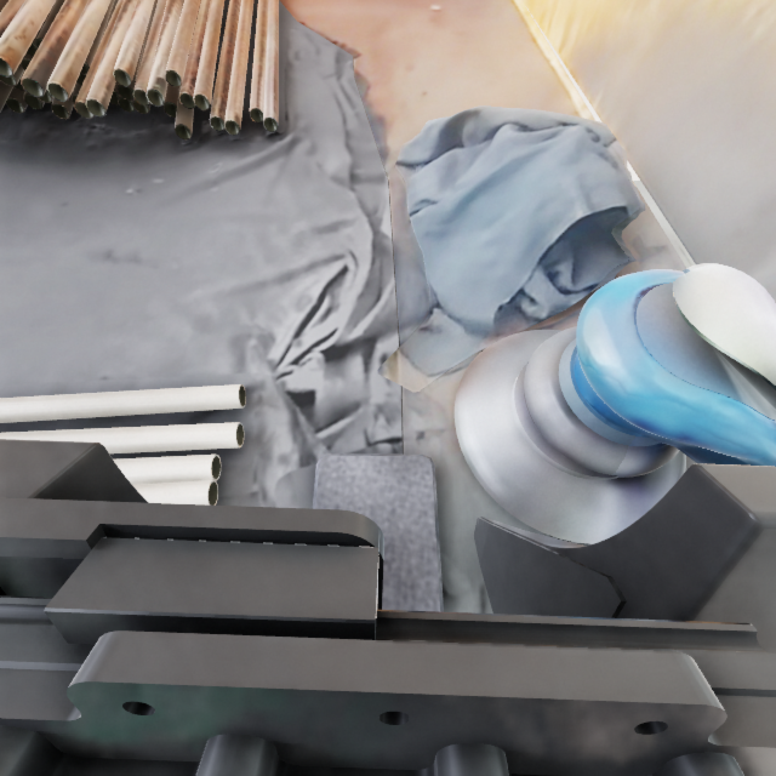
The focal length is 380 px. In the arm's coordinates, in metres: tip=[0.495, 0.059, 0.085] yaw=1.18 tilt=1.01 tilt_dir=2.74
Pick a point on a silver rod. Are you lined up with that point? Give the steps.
Silver rod: at (181, 469)
Going straight down, the gripper lands at: (386, 528)
Error right in the image ≈ -0.097 m
Error up in the image ≈ 0.021 m
Image right, in the arm's axes = (cos(yaw), sin(yaw)) = (cos(1.18), sin(1.18)) = (0.381, 0.925)
Image up, in the arm's axes = (-sin(yaw), cos(yaw)) = (-0.925, 0.381)
Move = error right · image right + error up · image up = -0.097 · (0.381, 0.925) + 0.021 · (-0.925, 0.381) = (-0.056, -0.082) m
Target = tip + move = (0.495, 0.059) + (-0.056, -0.082) = (0.439, -0.023) m
Distance to move = √((-0.056)² + (-0.082)²) = 0.099 m
Lined up (within 0.02 m)? 0.099 ≥ 0.02, so no
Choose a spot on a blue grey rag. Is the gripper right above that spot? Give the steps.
Blue grey rag: at (480, 234)
Going straight down, the gripper lands at: (386, 528)
Error right in the image ≈ 0.053 m
Error up in the image ≈ 0.176 m
Image right, in the arm's axes = (cos(yaw), sin(yaw)) = (cos(1.18), sin(1.18)) = (0.381, 0.925)
Image up, in the arm's axes = (-sin(yaw), cos(yaw)) = (-0.925, 0.381)
Move = error right · image right + error up · image up = 0.053 · (0.381, 0.925) + 0.176 · (-0.925, 0.381) = (-0.143, 0.116) m
Target = tip + move = (0.495, 0.059) + (-0.143, 0.116) = (0.352, 0.175) m
Distance to move = √((-0.143)² + 0.116²) = 0.184 m
Lined up (within 0.02 m)? 0.184 ≥ 0.02, so no
